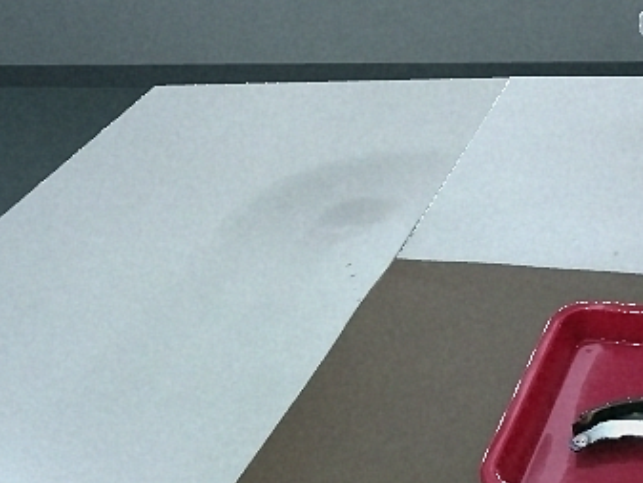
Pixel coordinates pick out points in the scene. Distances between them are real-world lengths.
The distance from the point at <481, 228> to the point at <103, 216> is 0.53 m.
The segment joining the point at <163, 264> and the point at <332, 86> has a length of 0.48 m.
The actual distance between the point at <323, 287> and the point at <426, 273> is close to 0.12 m.
From the viewpoint of this photo, the point at <103, 216> is 1.54 m away.
The distance from the camera to the point at <163, 264> comes out to 1.40 m.
Between the point at <426, 273> and the point at <327, 436>, the object deeper in the scene is the point at <426, 273>.
The depth of the point at <332, 86> is 1.74 m.
The point at <323, 287> lies at roughly 1.27 m from the camera.
